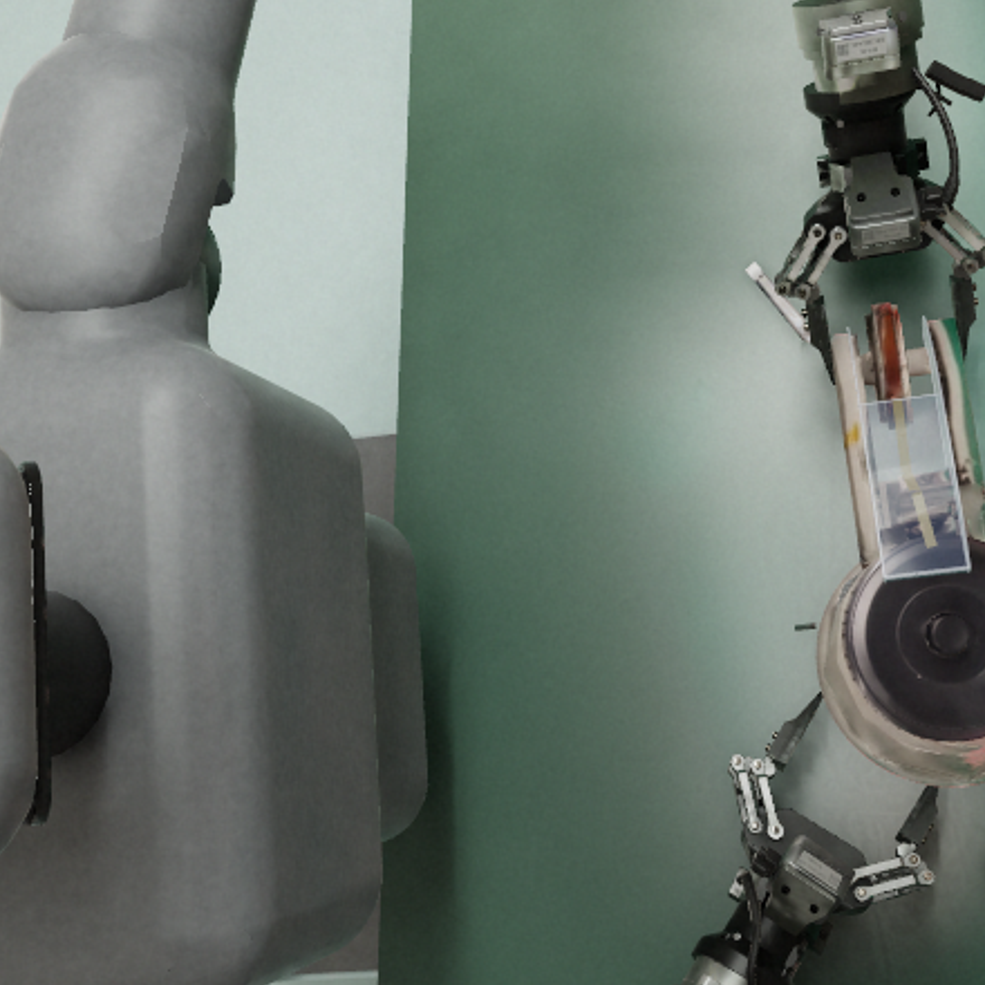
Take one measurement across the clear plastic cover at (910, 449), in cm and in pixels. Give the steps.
True size ≈ 4.9 cm
Edges: (866, 456), (951, 443)
Size in pixels = sqrt((951 - 866)^2 + (456 - 443)^2) = 86 px
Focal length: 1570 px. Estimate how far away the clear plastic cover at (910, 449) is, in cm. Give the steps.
Depth = focal length * true size / size in pixels = 1570 * 4.9 / 86 = 89.5 cm
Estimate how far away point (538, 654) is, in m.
1.15
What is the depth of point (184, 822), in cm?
66.6
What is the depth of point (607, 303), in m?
1.18
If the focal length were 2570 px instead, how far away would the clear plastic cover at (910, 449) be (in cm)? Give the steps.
Depth = focal length * true size / size in pixels = 2570 * 4.9 / 86 = 146.4 cm
